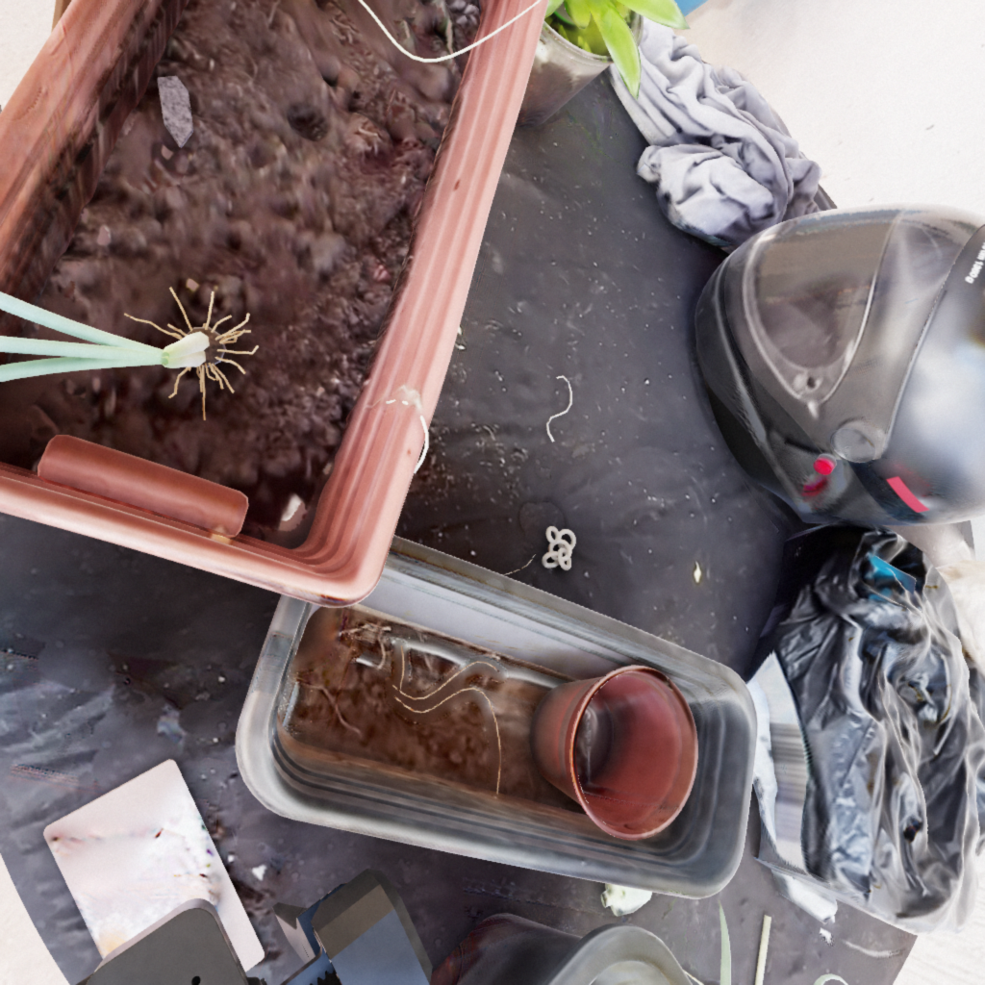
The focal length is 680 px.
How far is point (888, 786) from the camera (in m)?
0.507
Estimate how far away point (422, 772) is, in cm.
43.2
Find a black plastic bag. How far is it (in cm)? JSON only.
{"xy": [898, 819], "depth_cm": 51.4}
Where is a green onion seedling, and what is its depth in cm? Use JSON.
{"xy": [208, 349], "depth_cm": 32.0}
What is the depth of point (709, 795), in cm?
45.7
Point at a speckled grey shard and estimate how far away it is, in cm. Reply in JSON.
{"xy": [181, 106], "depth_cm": 35.1}
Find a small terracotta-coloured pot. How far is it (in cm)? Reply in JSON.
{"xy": [643, 772], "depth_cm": 46.9}
